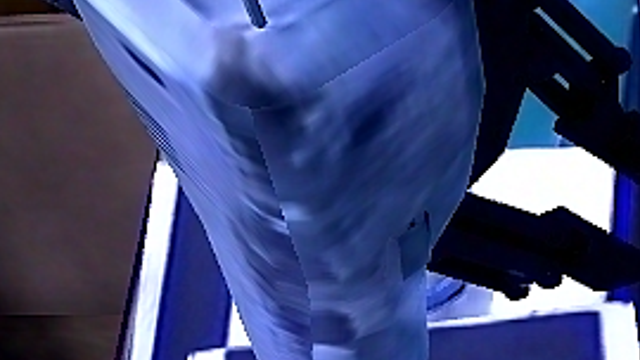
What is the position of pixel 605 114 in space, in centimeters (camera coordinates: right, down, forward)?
(7.5, -1.7, 47.7)

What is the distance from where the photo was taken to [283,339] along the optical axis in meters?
0.280

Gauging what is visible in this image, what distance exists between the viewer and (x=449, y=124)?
0.738 ft

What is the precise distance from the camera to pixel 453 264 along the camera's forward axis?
46.2 cm

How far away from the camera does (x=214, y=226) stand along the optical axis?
0.836 feet

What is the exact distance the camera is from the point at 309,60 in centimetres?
20.4

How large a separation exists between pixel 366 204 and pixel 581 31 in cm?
26.3

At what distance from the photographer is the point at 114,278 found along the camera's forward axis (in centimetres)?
81.6

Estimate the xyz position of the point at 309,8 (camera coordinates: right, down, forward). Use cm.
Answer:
(-0.1, -1.9, 20.4)

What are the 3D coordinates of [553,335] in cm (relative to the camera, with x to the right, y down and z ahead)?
(7.4, 4.9, 57.0)

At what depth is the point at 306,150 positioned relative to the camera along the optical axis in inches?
8.34

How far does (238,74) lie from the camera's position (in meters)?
0.205

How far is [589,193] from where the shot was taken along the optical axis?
600 millimetres
